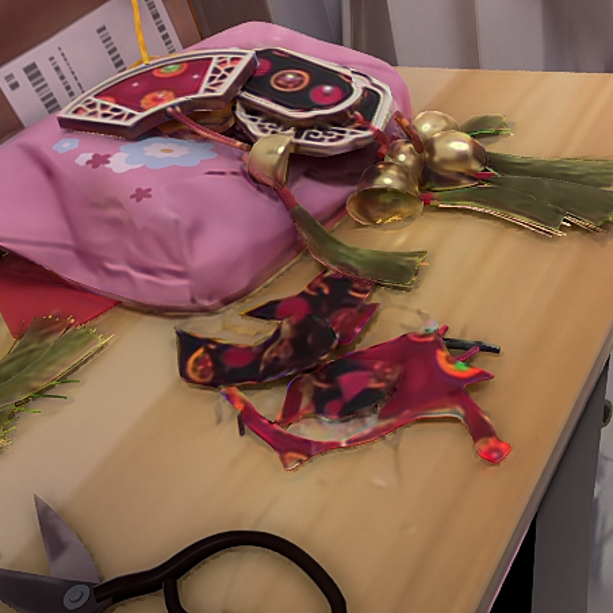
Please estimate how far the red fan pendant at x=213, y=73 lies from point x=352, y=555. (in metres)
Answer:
Best guess: 0.26m.
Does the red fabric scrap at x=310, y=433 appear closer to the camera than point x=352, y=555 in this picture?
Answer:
nope
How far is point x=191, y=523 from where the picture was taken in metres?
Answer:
0.27m from the camera.
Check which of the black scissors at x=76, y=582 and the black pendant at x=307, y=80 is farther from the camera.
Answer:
Probably the black pendant.
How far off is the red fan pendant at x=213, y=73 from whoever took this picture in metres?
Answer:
Around 0.39m.
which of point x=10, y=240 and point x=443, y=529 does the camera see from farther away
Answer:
It would be point x=10, y=240.
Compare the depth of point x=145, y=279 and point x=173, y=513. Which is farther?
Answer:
Point x=145, y=279, by depth.
